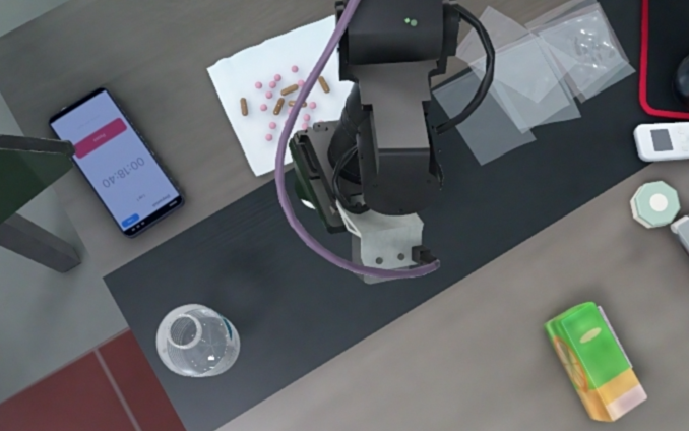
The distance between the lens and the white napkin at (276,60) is 93.9 cm.
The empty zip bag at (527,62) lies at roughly 93.8 cm from the camera.
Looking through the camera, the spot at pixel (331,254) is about 58.7 cm away.
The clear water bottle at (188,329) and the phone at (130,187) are 16.6 cm apart.
